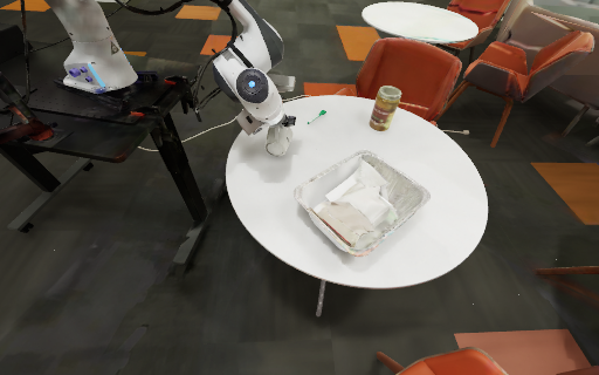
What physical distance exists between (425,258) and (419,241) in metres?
0.05

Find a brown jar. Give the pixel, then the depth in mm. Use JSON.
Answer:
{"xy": [385, 116], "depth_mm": 1001}

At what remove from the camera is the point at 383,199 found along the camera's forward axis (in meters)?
0.82

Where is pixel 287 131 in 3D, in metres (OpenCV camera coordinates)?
(-0.043, -0.196, 0.907)

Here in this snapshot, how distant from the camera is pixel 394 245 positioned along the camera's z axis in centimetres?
72.2

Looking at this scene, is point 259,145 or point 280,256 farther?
point 259,145

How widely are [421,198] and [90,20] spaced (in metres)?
1.05

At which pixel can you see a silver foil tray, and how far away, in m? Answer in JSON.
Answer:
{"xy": [405, 190], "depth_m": 0.767}

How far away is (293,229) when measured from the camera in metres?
0.74

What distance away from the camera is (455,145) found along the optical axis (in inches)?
40.35

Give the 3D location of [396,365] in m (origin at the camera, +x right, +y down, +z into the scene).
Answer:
(0.368, 0.675, 0.978)

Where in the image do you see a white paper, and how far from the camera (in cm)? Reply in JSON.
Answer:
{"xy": [365, 188], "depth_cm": 81.2}

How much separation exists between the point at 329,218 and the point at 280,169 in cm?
27.8

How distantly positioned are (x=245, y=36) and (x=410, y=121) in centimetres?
82.1

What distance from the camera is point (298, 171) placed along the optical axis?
0.89 m

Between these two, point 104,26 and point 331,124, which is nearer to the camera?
point 104,26

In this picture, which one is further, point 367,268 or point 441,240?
point 441,240

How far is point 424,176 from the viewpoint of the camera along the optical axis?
90.5 centimetres

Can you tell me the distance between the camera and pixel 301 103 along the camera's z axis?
117.0 centimetres

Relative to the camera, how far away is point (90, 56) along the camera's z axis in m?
0.78
